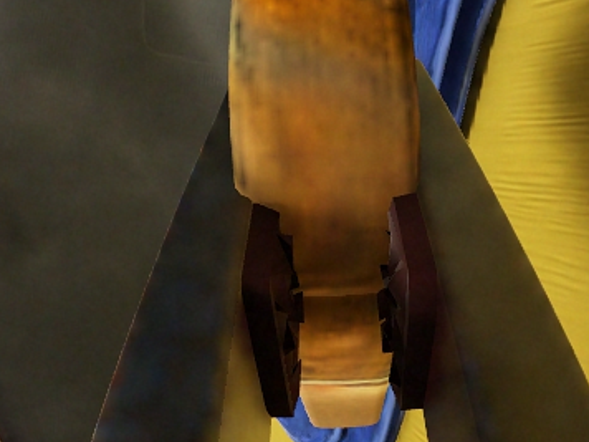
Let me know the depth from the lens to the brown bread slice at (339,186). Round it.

4 centimeters

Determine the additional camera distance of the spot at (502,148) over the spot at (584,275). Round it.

5 centimeters

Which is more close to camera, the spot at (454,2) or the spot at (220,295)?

the spot at (220,295)

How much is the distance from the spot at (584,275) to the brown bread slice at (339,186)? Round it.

19 centimeters

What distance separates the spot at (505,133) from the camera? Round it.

24 centimeters

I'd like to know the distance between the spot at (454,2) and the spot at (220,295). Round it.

24 centimeters

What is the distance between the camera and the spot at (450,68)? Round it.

26 centimeters

